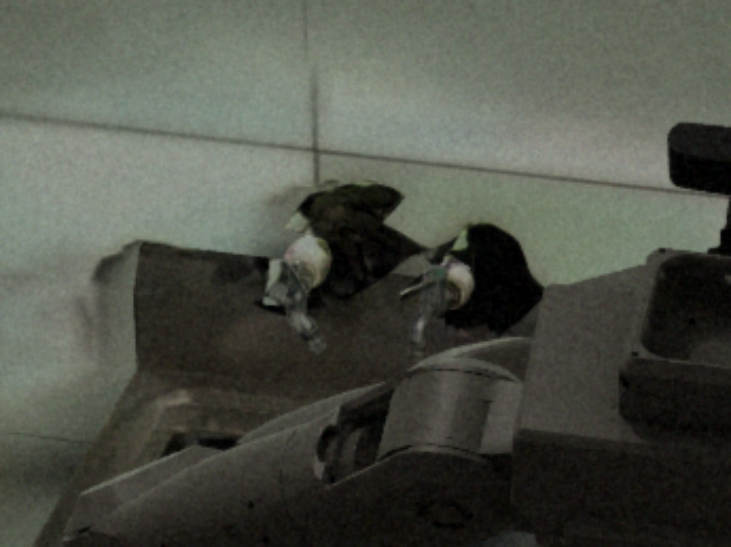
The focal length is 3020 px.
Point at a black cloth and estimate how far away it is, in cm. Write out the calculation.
Location: (361, 240)
Edge pixels: (333, 189), (383, 277)
Apparent span = sqrt((383 - 333)^2 + (277 - 189)^2) = 101 px
Physical span: about 10.6 cm
Depth = focal length * physical span / apparent span = 3020 * 10.6 / 101 = 317.0 cm
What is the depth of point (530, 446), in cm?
200.1
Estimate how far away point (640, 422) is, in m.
2.002
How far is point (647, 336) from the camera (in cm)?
205.1
